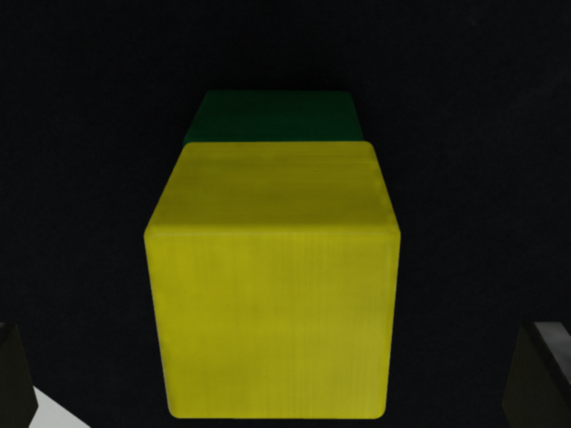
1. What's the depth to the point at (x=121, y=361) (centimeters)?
25.6
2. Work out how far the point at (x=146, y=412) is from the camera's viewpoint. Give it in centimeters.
27.0
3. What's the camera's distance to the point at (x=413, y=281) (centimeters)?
23.4
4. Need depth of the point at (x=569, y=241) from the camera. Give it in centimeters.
22.5
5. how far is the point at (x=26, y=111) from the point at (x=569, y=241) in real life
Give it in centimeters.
20.4
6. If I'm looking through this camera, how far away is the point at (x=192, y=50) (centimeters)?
19.4
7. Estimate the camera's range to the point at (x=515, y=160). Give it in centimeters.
21.0
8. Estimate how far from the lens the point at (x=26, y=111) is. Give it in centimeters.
20.4
